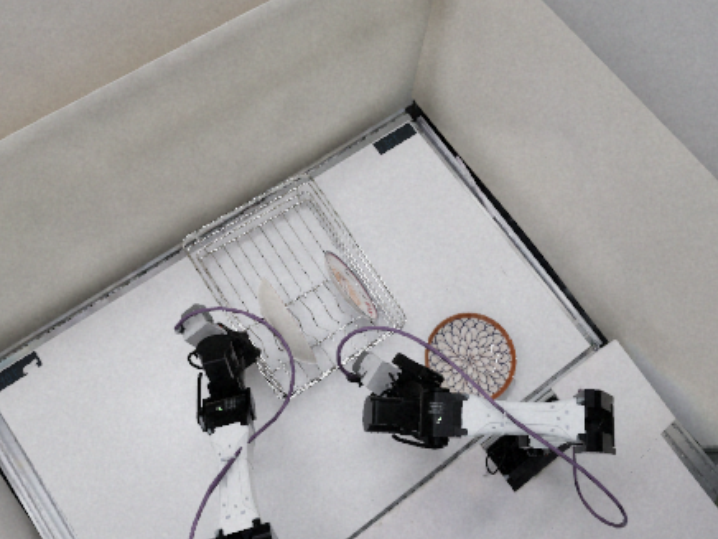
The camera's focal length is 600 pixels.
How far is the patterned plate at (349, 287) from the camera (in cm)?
124.9
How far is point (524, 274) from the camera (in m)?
1.410
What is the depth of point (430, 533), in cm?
124.1
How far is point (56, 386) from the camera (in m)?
1.241
